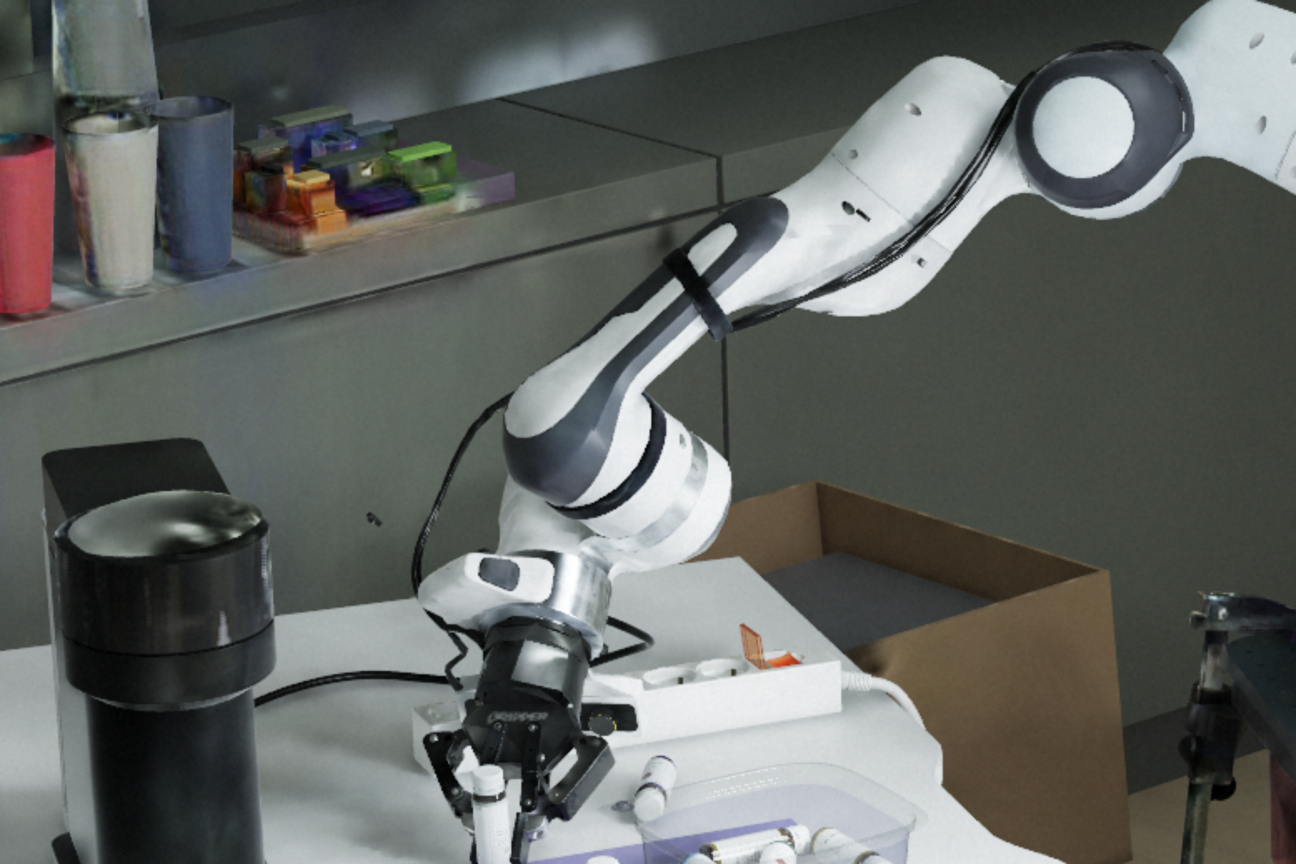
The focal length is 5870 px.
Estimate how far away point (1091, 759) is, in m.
5.39
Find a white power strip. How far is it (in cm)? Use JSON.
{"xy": [780, 698], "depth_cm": 429.8}
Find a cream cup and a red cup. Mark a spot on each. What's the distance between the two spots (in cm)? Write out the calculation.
Cream cup: at (110, 195), depth ~ 521.0 cm
Red cup: at (5, 247), depth ~ 516.0 cm
Difference across the image ~ 10.2 cm
Depth difference = 521.0 - 516.0 = 5.0 cm
Straight-line distance = sqrt(difference across the image**2 + depth difference**2) = sqrt(10.2**2 + 5.0**2) = 11.4 cm
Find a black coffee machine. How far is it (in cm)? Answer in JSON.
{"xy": [149, 838], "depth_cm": 387.2}
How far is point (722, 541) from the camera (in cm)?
558.3
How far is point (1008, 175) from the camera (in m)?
4.02
